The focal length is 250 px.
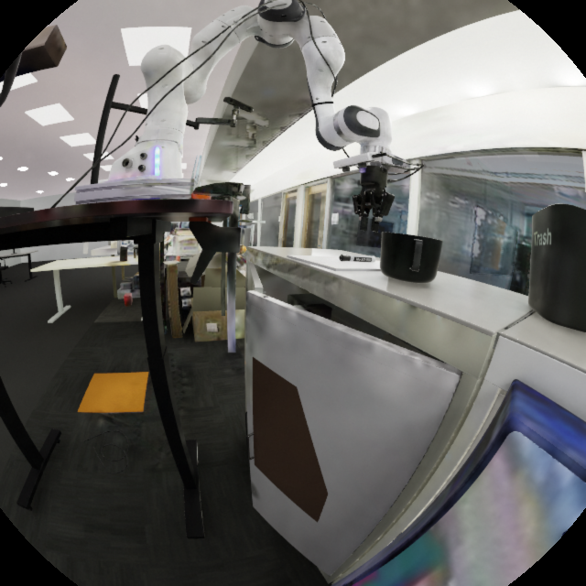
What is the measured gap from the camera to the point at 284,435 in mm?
502

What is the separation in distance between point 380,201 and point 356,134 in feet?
0.613

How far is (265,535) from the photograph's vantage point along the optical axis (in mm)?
673

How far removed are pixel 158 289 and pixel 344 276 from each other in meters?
0.497

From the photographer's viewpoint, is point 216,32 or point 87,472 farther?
point 87,472

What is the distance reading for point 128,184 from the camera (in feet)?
1.353

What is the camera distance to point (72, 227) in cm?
46.5

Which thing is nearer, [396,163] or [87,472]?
[396,163]

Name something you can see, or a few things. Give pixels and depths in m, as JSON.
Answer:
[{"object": "white notepad", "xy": [365, 268], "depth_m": 0.521}, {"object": "cabinet door", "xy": [330, 388], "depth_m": 0.384}, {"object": "black mug", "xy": [406, 265], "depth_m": 0.411}]

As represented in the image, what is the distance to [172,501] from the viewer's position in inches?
29.58

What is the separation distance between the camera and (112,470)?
79.8 cm

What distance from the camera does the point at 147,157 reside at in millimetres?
451

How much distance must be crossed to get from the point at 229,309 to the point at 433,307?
1.321 feet

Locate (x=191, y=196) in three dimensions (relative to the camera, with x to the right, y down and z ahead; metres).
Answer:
(-0.205, -0.195, 0.453)

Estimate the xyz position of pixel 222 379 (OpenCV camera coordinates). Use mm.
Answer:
(-547, 667, 1800)

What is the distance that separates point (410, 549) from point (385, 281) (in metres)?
0.406

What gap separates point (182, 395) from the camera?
5.048ft

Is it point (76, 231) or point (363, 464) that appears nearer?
point (363, 464)
